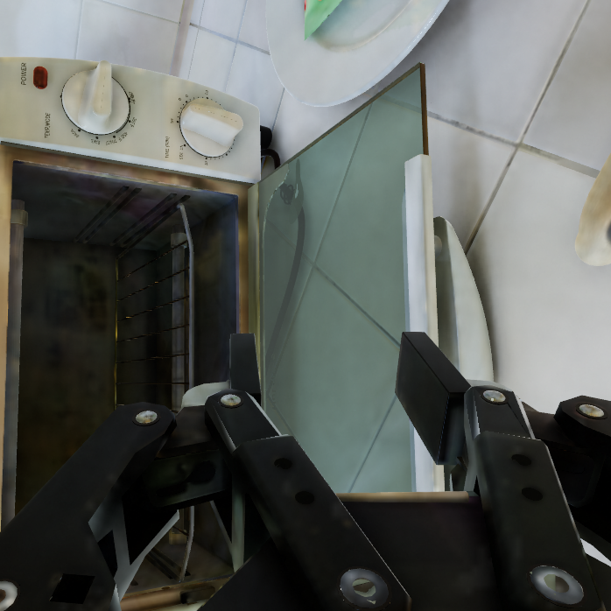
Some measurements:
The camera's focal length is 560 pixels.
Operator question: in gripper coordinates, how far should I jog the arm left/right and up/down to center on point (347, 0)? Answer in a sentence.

The gripper should go 1.7 inches right and 5.0 inches up.

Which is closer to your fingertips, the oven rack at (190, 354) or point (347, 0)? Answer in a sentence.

It's the oven rack at (190, 354) that's closer.

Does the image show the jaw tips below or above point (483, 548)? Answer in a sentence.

The jaw tips appear above point (483, 548) in the image.

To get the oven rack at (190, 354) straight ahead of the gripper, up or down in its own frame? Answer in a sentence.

The gripper should go down.

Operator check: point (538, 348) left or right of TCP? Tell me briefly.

right

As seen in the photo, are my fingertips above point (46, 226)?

No.

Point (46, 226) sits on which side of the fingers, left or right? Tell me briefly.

Going by the photo, left.

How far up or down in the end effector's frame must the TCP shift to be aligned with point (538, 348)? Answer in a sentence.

The gripper's vertical error to point (538, 348), expressed in its own frame, is 0.8 inches down.

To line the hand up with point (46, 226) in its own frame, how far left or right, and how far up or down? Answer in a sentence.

Aligning the claw with point (46, 226) in the gripper frame takes 7.3 inches left and 1.2 inches down.

